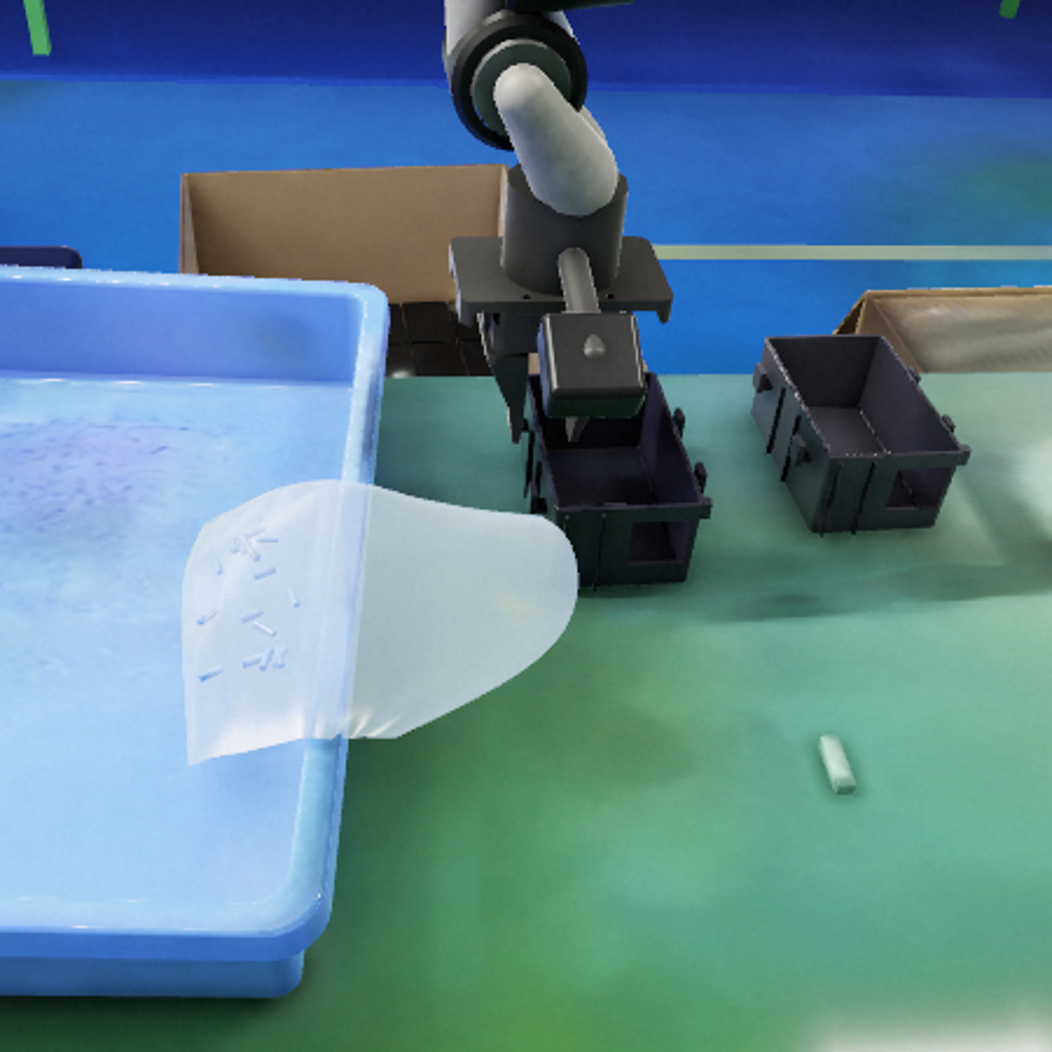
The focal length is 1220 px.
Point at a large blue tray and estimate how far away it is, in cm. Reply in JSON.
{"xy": [3, 625], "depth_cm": 59.9}
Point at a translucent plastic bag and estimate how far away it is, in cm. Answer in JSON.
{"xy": [414, 616], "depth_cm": 53.1}
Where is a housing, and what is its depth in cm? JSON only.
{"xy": [856, 410], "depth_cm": 79.2}
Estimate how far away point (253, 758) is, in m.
0.545
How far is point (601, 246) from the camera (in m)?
0.563
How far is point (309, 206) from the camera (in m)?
1.886
